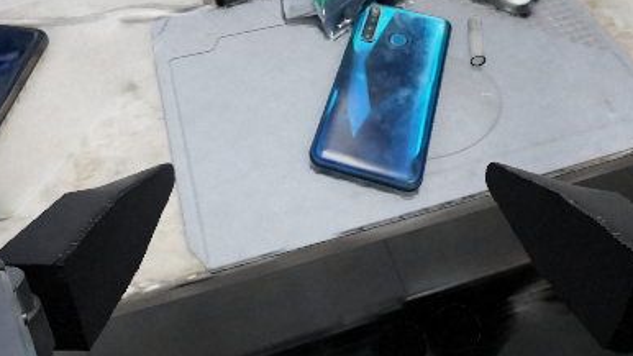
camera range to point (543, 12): 35 centimeters
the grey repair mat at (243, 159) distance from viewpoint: 27 centimeters
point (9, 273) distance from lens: 6 centimeters
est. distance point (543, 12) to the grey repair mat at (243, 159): 28 centimeters
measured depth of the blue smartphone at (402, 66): 30 centimeters
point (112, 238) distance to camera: 8 centimeters
